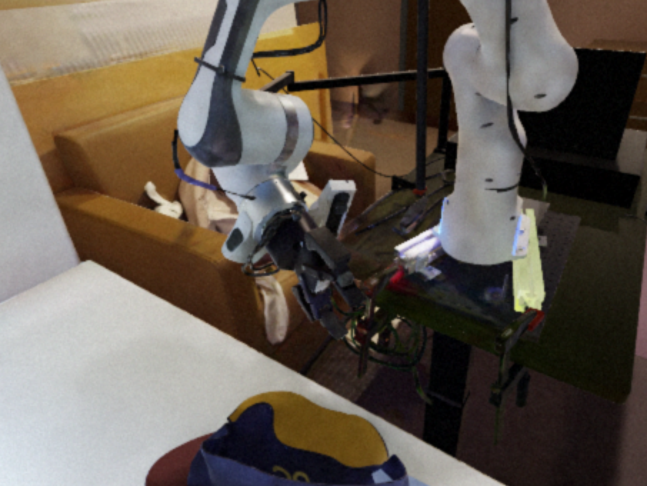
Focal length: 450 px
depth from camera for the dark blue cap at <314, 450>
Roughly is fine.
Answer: From the viewpoint of this photo, the dark blue cap at <314, 450> is 52 centimeters away.
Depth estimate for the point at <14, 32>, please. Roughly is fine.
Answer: In this image, the depth of the point at <14, 32> is roughly 139 centimeters.
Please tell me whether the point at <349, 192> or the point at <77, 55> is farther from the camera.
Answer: Seen from the camera, of the point at <349, 192> and the point at <77, 55> the further one is the point at <77, 55>.
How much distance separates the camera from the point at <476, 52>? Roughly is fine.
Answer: The point at <476, 52> appears at a camera distance of 65 centimeters.
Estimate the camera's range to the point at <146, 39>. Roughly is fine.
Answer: Along the camera's viewing axis, the point at <146, 39> is 174 centimeters out.
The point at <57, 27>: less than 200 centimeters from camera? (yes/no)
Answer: yes
